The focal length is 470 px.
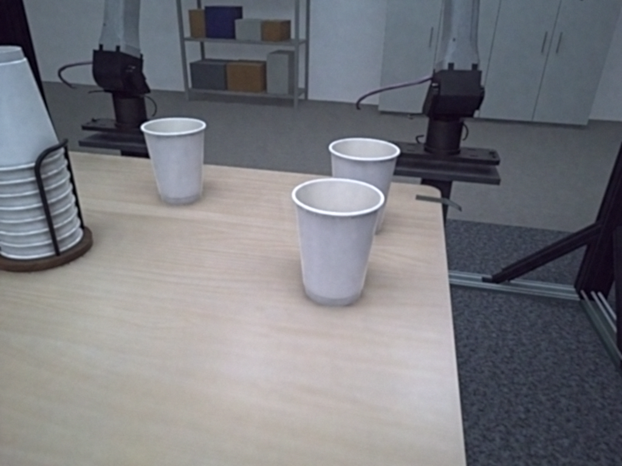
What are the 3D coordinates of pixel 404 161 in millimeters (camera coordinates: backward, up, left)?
(-896, 138, -178)

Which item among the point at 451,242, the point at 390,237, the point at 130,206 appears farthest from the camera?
the point at 451,242

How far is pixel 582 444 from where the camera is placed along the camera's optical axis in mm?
1188

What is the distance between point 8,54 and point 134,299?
0.872 ft

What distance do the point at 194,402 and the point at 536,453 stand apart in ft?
3.644

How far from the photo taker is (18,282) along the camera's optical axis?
1.642 feet

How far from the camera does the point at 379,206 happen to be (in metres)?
0.430

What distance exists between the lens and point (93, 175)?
31.14 inches

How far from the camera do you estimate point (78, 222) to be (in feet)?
1.845

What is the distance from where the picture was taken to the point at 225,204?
0.696 metres

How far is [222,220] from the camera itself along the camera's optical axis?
0.648 meters

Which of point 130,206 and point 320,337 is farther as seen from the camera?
point 130,206

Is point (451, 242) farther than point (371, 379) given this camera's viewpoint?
Yes

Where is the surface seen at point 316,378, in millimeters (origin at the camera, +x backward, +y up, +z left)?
(-386, -120, -5)

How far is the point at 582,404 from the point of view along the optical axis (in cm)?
130.6

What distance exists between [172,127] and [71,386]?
0.438 metres

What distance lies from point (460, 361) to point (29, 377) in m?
1.300

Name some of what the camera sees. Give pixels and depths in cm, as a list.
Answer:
- double cup holder (48,262): 51.9 cm
- white paper cup (163,135): 62.9 cm
